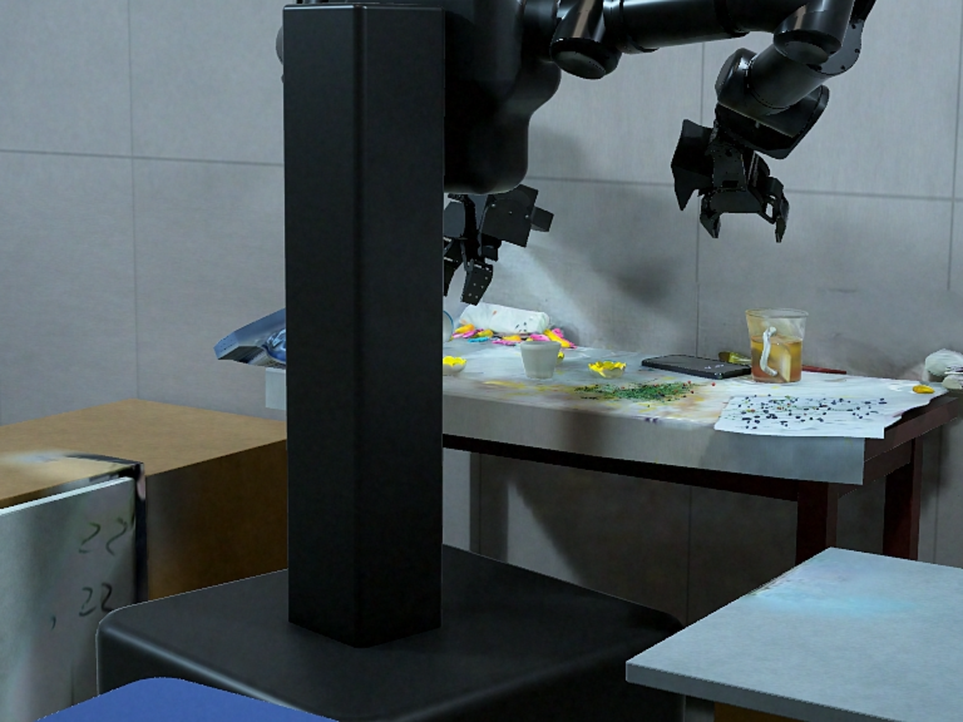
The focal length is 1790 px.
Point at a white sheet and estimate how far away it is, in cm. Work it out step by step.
Position in the image: (734, 415)
Opposite edges: (721, 412), (883, 419)
Apparent span = √((883 - 721)² + (419 - 412)²) = 162 px
Actual span ≈ 20.5 cm
Distance from the camera = focal length · actual span / apparent span = 1790 · 20.5 / 162 = 226.5 cm
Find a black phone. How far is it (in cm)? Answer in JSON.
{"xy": [714, 372], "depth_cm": 260.1}
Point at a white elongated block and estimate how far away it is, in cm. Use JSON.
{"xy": [497, 319], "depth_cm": 292.3}
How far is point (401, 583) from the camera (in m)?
2.292
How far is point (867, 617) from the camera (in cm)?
196.4
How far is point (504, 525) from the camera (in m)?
3.028
